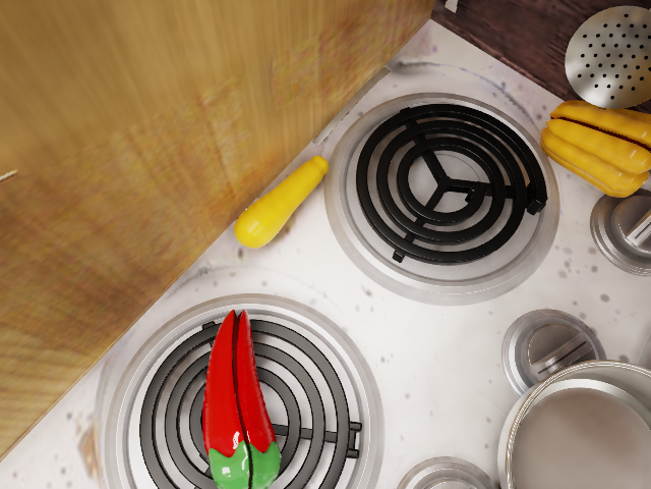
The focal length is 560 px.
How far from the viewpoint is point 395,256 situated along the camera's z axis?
30.8cm

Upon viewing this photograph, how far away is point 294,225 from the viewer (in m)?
0.327

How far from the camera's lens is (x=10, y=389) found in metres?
0.242

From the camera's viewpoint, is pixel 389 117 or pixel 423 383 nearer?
pixel 423 383

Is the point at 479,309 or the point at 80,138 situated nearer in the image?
the point at 80,138

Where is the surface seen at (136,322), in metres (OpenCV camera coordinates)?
(-0.102, 0.042, 0.304)

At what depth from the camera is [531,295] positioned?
0.314 meters

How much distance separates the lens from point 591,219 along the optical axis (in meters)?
0.330

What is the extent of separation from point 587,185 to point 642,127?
5.0 cm

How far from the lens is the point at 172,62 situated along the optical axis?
0.196 m

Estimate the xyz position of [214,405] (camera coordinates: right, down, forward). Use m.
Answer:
(-0.048, 0.070, 0.244)

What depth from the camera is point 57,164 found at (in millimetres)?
181

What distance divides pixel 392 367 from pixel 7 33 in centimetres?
22.8

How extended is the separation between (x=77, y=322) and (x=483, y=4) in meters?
0.295

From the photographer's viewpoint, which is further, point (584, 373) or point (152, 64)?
point (584, 373)

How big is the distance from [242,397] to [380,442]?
77 millimetres

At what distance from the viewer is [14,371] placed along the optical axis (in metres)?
0.236
